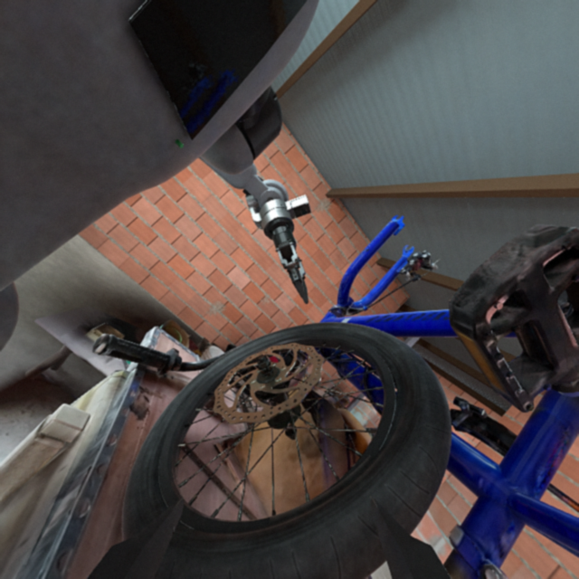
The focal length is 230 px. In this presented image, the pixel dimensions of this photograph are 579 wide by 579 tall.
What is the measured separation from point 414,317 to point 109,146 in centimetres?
40.5

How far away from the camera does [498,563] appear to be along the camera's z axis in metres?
0.17

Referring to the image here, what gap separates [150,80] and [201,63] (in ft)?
0.10

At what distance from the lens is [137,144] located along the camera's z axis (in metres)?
0.14

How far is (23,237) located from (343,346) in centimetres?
39.3

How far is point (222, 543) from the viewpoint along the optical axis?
175 mm

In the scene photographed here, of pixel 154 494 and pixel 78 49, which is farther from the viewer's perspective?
pixel 154 494

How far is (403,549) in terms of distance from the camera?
0.283 ft

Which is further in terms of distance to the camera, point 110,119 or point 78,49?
point 110,119

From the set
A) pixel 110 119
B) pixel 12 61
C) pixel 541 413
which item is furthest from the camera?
pixel 541 413

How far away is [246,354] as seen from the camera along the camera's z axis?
18.61 inches

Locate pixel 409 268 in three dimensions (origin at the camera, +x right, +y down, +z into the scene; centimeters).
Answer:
(30.3, -5.4, 59.4)

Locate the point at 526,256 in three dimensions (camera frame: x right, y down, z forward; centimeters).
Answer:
(12.0, -1.7, 11.9)

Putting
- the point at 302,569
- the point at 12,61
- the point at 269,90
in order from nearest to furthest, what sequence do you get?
the point at 12,61, the point at 302,569, the point at 269,90

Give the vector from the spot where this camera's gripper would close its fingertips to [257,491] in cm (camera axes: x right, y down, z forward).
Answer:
(-5.2, 26.3, 30.2)

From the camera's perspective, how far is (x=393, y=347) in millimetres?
334

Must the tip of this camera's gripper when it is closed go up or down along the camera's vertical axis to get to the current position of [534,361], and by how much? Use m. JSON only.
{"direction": "up", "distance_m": 0.063}

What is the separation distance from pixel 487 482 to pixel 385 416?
0.09 metres

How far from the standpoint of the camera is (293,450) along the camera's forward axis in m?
0.44

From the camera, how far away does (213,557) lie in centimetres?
16.8

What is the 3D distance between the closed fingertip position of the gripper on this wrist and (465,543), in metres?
0.18

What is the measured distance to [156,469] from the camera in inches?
10.85

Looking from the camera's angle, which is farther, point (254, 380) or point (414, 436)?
point (254, 380)

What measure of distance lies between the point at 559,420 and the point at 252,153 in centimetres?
44.3

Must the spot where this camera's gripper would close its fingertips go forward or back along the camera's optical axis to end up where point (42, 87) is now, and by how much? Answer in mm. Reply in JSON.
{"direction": "back", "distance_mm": 39}

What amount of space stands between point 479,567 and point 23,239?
386 millimetres

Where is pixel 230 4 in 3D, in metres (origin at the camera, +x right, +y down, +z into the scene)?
(-0.029, -0.142, 0.116)
